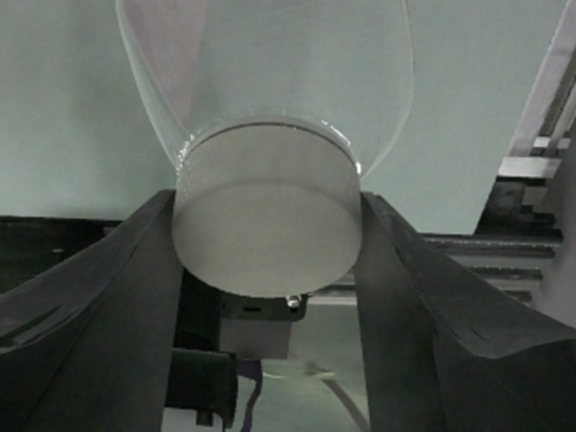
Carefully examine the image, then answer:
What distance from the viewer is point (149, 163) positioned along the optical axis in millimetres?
468

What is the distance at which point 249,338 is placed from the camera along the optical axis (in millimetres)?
583

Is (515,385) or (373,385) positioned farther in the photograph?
(373,385)

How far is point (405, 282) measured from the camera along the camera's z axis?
0.100 m

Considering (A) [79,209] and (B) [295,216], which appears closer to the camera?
(B) [295,216]

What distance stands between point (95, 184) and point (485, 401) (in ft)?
1.478

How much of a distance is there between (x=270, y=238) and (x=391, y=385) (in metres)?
0.043

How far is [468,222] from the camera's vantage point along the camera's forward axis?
518mm

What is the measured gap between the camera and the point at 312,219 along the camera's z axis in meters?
0.135

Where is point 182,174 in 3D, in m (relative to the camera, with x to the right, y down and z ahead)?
(-0.023, -0.009, 0.142)

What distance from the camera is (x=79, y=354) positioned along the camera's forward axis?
8.1 cm

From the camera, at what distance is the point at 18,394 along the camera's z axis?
0.063m

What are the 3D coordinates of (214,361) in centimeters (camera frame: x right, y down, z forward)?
(-4.9, 9.7, 43.4)

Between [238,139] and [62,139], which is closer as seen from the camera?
[238,139]

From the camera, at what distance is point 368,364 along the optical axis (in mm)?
133

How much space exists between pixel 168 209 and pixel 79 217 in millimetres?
391

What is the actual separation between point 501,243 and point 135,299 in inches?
19.18
